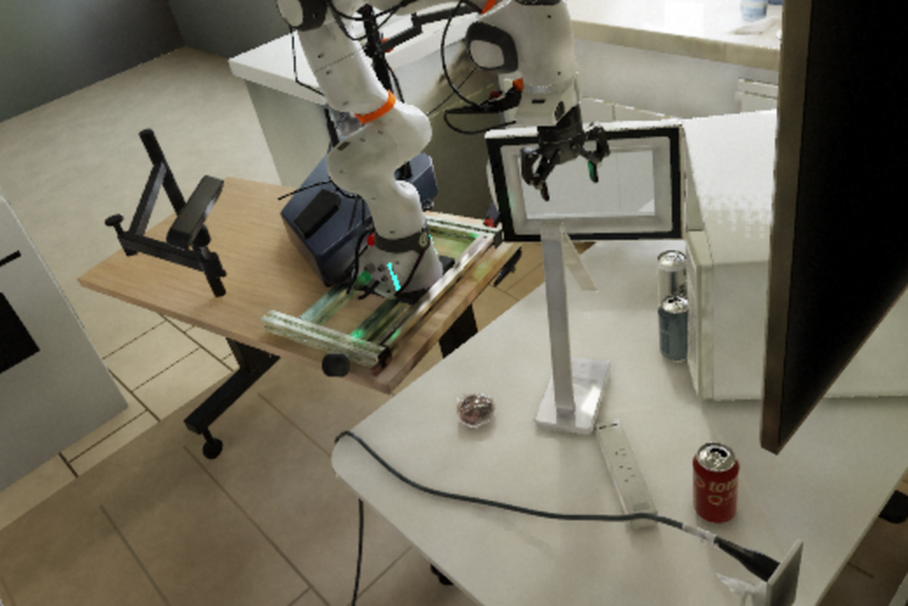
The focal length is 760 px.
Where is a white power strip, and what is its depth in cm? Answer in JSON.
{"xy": [614, 450], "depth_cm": 126.9}
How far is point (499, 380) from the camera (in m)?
1.504
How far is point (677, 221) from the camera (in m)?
1.708
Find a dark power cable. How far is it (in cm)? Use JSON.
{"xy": [616, 517], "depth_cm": 105.8}
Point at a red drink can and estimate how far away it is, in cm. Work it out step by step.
Position in the image: (723, 470)
Opposite edges: (716, 441), (716, 523)
Size in pixels = 523 - 441 = 82 px
Physical size ~ 12.6 cm
Distance from the camera = focal length * physical size / size in pixels = 760 * 12.6 / 82 = 116.8 cm
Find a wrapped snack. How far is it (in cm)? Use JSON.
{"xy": [467, 414], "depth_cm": 139.6}
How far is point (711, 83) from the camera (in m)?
2.258
